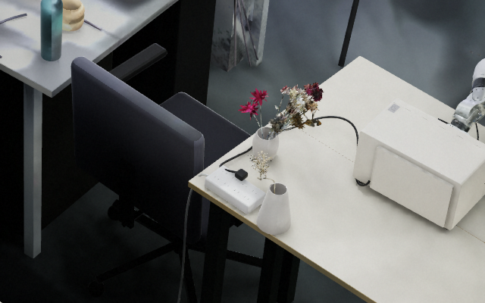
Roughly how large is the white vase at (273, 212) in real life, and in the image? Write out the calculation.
True span ≈ 13.6 cm
Edges: (273, 183), (273, 234)
Span in the image = 234 - 183 = 51 px
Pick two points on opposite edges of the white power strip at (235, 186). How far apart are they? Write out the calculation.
True span ≈ 9.4 cm
Edges: (226, 200), (246, 172)
Span in the image = sqrt((246 - 226)^2 + (200 - 172)^2) = 34 px
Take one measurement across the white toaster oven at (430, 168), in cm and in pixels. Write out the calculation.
True span ≈ 37.4 cm
Edges: (361, 130), (482, 196)
Span in the image = sqrt((482 - 361)^2 + (196 - 130)^2) = 138 px
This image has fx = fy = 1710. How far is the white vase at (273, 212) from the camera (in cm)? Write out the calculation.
Depth = focal length * true span / span in the image = 1710 * 13.6 / 51 = 456.0 cm
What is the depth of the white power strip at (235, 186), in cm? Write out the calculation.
Depth = focal length * true span / span in the image = 1710 * 9.4 / 34 = 472.8 cm
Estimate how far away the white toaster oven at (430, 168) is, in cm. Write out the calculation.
Depth = focal length * true span / span in the image = 1710 * 37.4 / 138 = 463.4 cm
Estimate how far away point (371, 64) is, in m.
4.979
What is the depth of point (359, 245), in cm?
442.6
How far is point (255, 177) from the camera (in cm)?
458.0
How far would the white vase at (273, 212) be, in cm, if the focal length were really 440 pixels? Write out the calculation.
Depth = focal length * true span / span in the image = 440 * 13.6 / 51 = 117.3 cm
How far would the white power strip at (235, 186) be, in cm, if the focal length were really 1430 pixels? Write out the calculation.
Depth = focal length * true span / span in the image = 1430 * 9.4 / 34 = 395.4 cm
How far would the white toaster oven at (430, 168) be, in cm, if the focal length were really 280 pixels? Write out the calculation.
Depth = focal length * true span / span in the image = 280 * 37.4 / 138 = 75.9 cm
